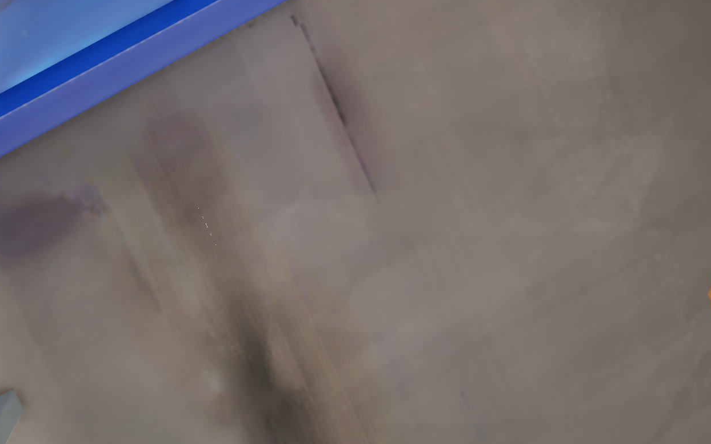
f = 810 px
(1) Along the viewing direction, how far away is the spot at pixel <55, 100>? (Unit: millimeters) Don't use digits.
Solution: five hundred ninety millimetres
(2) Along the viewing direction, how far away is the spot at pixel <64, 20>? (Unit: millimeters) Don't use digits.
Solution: three hundred eighty millimetres
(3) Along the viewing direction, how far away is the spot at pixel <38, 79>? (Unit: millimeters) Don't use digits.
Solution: four hundred sixty-three millimetres
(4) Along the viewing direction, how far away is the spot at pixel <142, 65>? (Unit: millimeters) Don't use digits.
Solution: six hundred sixty-six millimetres
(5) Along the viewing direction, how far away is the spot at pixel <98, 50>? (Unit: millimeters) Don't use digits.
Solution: four hundred seventy-one millimetres
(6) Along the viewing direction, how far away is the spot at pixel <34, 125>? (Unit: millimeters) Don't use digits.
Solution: six hundred fifty-two millimetres
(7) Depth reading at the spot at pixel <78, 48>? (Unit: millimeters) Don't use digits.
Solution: four hundred sixty millimetres
